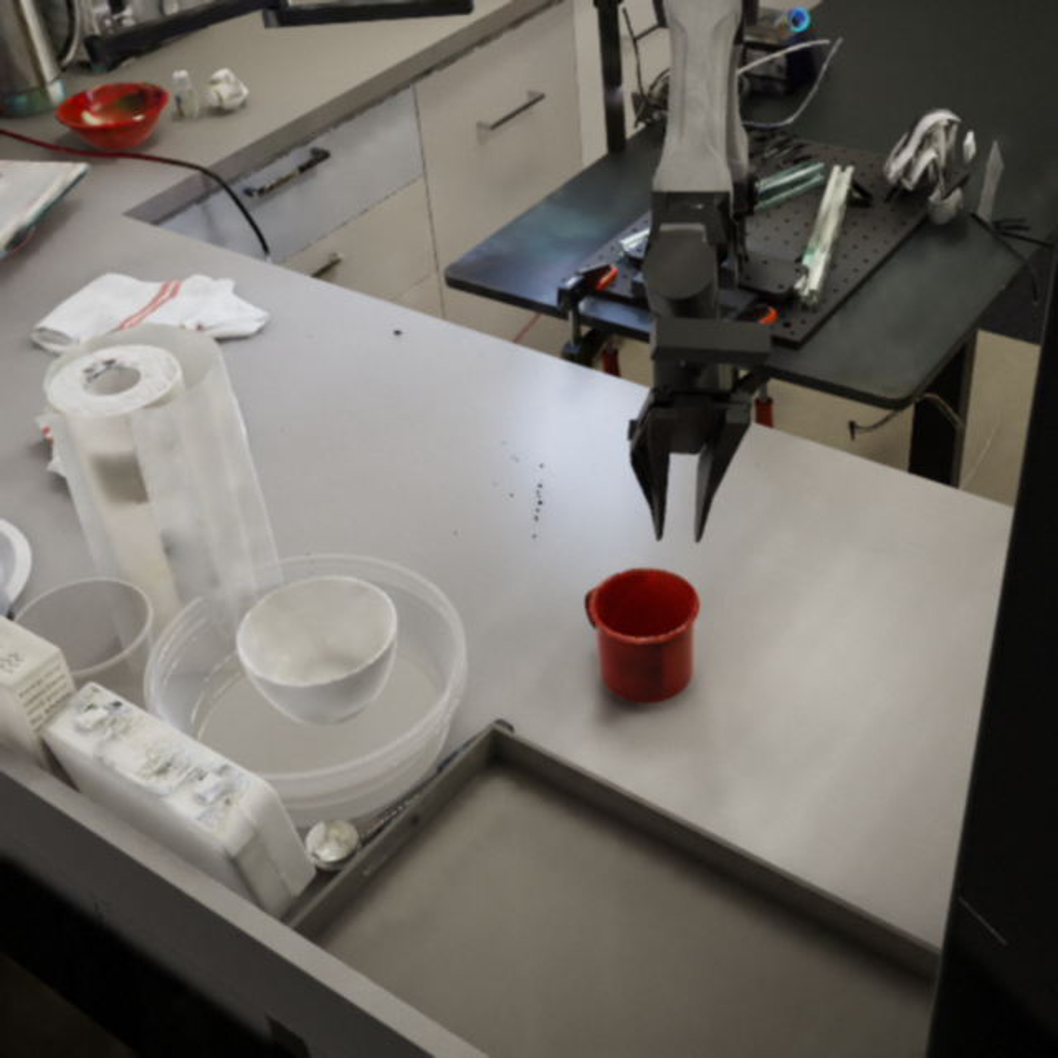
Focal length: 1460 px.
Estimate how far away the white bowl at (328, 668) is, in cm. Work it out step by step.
True size ≈ 12.6 cm
Edges: (238, 652), (395, 652)
Size in the image = 395 − 238 = 157 px
Distance = focal length × true size ÷ size in the image = 1460 × 12.6 ÷ 157 = 117.2 cm
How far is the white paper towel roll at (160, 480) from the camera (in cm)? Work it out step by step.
True size ≈ 23.5 cm
Edges: (117, 330), (194, 599)
Size in the image = √((194 − 117)² + (599 − 330)²) = 280 px
Distance = focal length × true size ÷ size in the image = 1460 × 23.5 ÷ 280 = 122.5 cm
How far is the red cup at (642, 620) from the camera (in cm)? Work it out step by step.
True size ≈ 11.4 cm
Edges: (642, 568), (642, 703)
Size in the image = 703 − 568 = 135 px
Distance = focal length × true size ÷ size in the image = 1460 × 11.4 ÷ 135 = 123.3 cm
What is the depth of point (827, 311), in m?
1.59
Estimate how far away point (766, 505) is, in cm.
142.4
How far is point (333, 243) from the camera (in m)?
2.45
